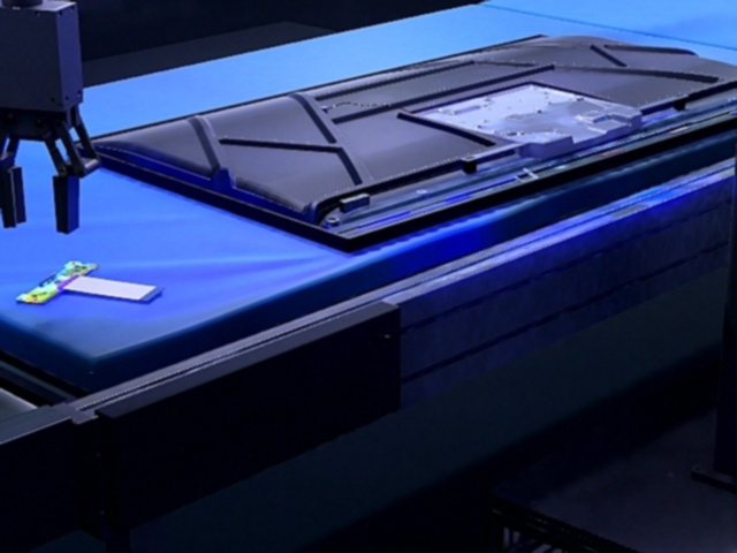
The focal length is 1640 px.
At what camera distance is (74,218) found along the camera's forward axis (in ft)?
5.095

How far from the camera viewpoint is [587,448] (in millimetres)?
2139

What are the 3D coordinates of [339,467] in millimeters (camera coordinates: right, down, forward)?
(-54, 349, 3003)

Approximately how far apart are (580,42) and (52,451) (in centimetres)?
135.4

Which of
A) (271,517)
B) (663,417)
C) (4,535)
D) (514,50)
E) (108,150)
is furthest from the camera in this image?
(271,517)

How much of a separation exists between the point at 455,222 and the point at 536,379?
160.8cm

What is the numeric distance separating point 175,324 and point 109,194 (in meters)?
0.423

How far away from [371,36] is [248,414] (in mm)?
1329

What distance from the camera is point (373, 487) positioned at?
2926 mm

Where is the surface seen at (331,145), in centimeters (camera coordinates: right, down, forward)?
(-4.4, -15.4, 193.5)

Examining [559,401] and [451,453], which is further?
[559,401]

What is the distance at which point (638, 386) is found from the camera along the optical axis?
3330 millimetres

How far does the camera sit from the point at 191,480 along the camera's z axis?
1467 mm

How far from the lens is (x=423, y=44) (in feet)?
8.709

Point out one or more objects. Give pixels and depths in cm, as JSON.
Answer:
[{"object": "large black panel", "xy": [454, 114], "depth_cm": 208.9}, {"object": "circuit board", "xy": [48, 292], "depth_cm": 160.3}]

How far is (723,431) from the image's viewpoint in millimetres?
2026

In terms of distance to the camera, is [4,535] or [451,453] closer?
[4,535]

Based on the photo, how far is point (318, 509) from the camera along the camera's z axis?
2.852 metres
